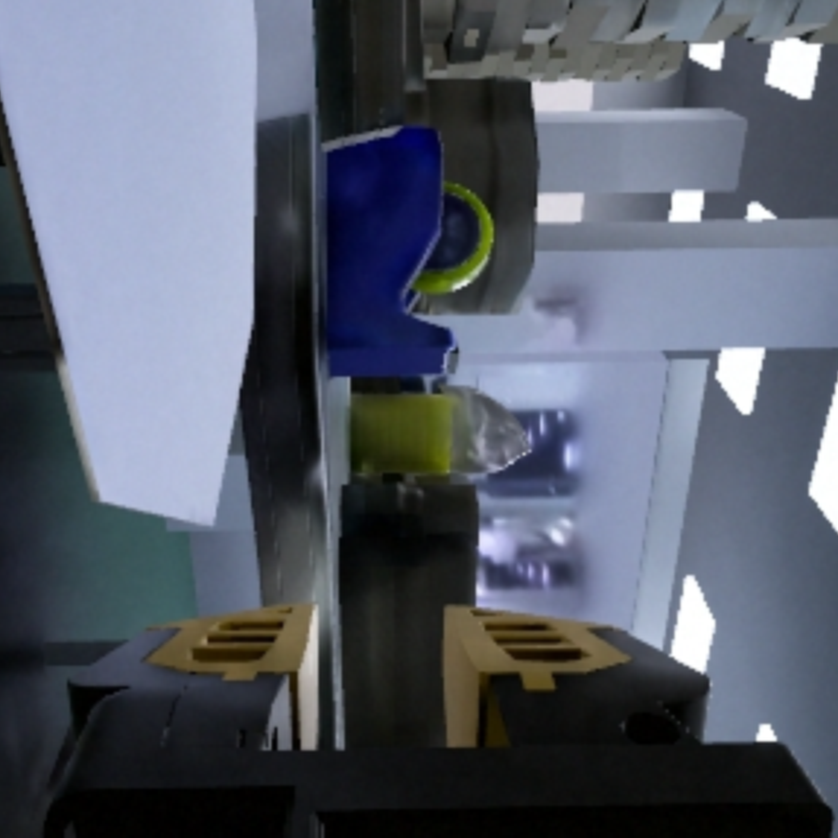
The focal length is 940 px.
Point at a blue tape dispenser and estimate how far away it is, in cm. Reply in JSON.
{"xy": [445, 232], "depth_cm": 78.5}
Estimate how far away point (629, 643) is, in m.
0.13
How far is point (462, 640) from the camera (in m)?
0.13
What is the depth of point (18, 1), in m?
0.16
